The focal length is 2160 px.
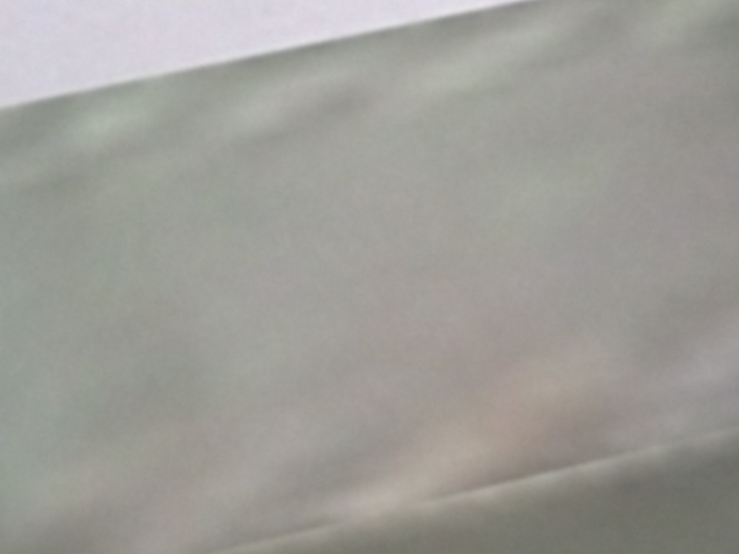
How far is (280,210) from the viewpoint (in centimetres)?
24.8

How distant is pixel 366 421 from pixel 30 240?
0.162ft

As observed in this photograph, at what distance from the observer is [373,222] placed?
9.66 inches

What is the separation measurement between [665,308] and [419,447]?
0.103 ft

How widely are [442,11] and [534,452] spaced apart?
35.6 centimetres

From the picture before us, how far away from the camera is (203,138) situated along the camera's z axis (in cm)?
25.8

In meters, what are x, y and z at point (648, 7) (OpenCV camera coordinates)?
(0.035, -0.033, 0.267)

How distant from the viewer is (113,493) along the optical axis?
22.2 centimetres

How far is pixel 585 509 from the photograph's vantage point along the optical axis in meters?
0.221

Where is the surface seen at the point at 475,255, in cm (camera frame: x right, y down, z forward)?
(1.2, -0.2, 24.0)

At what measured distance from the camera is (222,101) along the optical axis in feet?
0.862

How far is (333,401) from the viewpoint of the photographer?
0.227 meters

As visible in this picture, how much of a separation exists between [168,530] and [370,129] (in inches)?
2.39

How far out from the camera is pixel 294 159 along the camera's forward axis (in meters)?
0.254

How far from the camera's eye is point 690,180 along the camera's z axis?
24.5cm

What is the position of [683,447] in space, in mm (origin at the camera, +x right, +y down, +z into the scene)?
(32, 17, 219)

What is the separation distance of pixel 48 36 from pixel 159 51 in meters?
0.032
